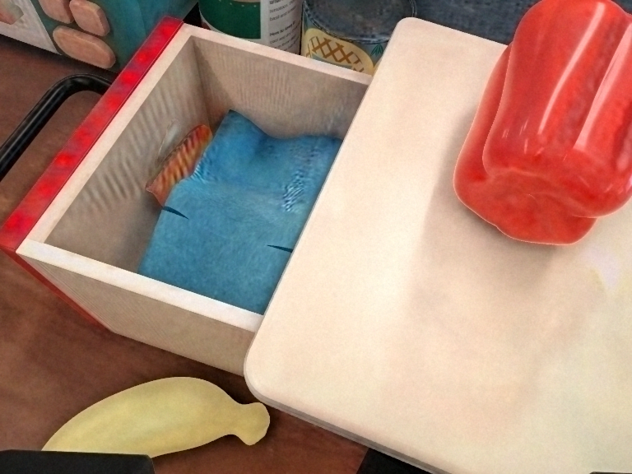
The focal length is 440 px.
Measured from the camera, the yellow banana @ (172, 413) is 0.17 metres away.
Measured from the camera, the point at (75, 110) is 0.27 metres away.
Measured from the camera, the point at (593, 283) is 0.12 metres away.
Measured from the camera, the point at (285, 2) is 0.25 metres away.
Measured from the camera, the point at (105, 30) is 0.24 metres away.
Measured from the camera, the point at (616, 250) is 0.13 metres away.
